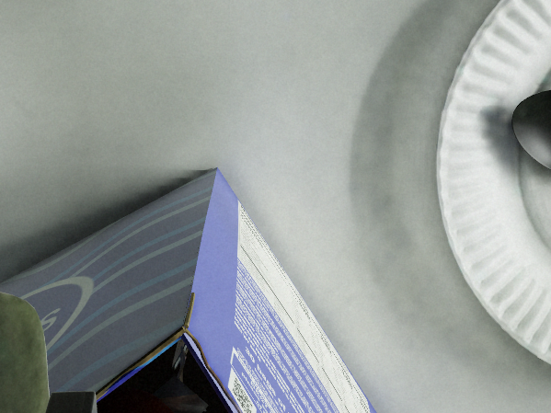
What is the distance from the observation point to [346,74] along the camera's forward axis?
0.45 m

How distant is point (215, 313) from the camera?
11.15 inches

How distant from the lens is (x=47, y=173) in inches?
18.23

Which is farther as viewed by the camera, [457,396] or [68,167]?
[457,396]

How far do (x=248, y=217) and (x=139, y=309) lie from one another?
170 mm

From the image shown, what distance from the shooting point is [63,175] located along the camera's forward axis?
463 mm

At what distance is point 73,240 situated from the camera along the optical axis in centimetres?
47.2

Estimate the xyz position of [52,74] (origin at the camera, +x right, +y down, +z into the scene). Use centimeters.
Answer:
(-10.4, -6.1, 45.0)

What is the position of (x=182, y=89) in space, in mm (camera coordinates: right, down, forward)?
(-43, -54, 453)

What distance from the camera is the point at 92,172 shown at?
46.3cm

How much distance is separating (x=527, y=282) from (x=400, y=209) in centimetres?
6.7

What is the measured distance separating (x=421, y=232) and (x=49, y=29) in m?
0.20

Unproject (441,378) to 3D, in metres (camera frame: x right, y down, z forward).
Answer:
(0.082, 0.085, 0.492)

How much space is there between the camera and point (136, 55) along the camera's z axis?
0.45 meters

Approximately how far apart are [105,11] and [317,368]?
0.614 feet

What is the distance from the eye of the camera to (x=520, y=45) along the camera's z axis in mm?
437

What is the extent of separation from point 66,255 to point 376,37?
174 mm

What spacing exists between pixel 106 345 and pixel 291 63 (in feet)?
0.67

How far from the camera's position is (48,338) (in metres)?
0.34

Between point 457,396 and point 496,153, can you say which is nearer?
point 496,153
